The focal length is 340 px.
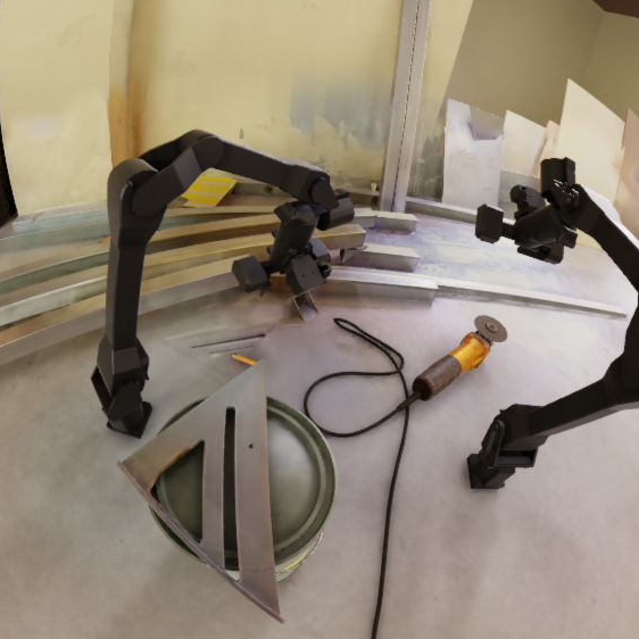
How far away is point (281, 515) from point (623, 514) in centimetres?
75.5

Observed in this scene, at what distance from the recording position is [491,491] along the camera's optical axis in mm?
489

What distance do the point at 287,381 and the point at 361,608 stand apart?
408mm

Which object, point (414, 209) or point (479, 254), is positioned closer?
point (479, 254)

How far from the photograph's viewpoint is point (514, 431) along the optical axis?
1.349ft

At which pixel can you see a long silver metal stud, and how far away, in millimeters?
[474,285], 932 millimeters

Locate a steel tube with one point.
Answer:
(359, 284)

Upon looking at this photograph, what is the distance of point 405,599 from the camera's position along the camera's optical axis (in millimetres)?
351

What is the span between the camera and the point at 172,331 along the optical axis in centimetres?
67.2

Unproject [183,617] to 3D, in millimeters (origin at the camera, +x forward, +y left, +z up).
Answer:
(300, 191, -381)

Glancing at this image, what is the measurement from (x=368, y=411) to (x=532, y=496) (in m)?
0.359

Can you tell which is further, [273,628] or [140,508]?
[140,508]

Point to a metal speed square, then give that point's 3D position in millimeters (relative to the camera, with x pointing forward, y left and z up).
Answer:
[213,408], at (289, 96, -79)

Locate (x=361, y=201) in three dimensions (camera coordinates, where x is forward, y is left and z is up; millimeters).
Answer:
(1283, -157, 464)

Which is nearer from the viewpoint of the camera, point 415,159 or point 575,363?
point 575,363

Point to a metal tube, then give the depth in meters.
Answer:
[382, 206], 1.251 meters

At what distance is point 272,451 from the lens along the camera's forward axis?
279mm

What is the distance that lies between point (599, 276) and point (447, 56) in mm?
1300

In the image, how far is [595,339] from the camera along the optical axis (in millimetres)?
892

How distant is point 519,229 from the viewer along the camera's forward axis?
0.491 m

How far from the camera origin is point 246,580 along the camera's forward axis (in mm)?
183
